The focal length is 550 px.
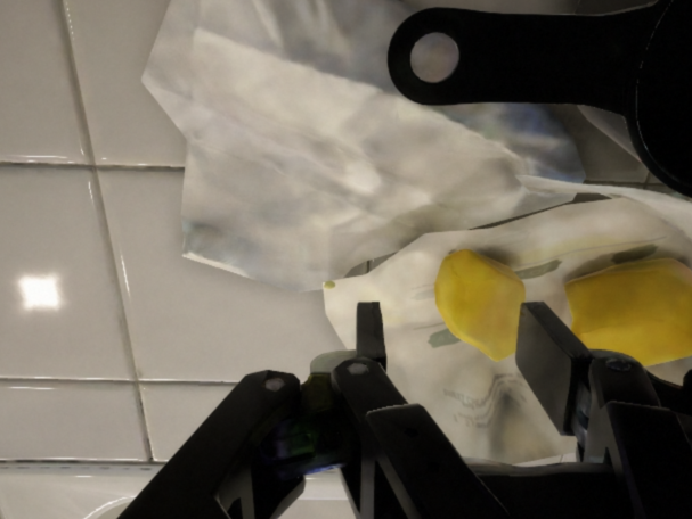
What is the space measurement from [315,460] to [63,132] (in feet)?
0.54

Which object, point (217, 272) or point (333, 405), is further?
point (217, 272)

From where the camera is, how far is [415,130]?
195mm

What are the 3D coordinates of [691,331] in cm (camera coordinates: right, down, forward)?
(13.7, 2.9, 21.7)

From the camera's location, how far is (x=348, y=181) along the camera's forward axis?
0.21 metres

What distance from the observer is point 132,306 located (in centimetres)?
24.7

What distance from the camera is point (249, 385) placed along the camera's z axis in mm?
116

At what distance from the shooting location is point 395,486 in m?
0.09

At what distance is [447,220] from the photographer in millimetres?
224

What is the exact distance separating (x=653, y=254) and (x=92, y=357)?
0.26 m

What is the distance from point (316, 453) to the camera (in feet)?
0.39

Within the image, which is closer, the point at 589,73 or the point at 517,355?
the point at 589,73

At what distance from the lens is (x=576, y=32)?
0.14 meters

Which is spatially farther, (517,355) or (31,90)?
(31,90)

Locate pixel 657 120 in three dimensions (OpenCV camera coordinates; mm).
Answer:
(116, -52, 203)

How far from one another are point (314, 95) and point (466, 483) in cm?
14.2

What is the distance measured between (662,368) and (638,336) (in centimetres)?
4.3

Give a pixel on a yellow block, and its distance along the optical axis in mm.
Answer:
(473, 301), 210 mm
